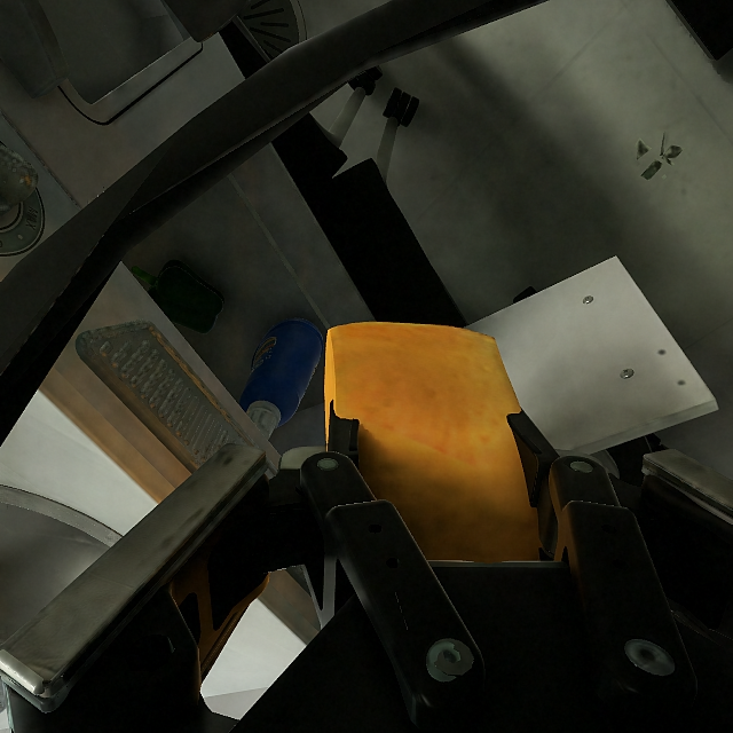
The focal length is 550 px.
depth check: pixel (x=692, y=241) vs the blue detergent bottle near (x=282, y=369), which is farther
Pixel (x=692, y=241) lies farther out.
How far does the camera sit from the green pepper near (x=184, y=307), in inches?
Looks like 17.3 inches.
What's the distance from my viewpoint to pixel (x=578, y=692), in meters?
Looks like 0.071 meters.
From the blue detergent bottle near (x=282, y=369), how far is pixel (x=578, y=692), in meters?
Straight line: 0.359 meters.
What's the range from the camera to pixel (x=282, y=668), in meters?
I'd say 0.302 meters.
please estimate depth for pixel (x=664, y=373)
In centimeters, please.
It's roughly 31.7 centimeters from the lens.
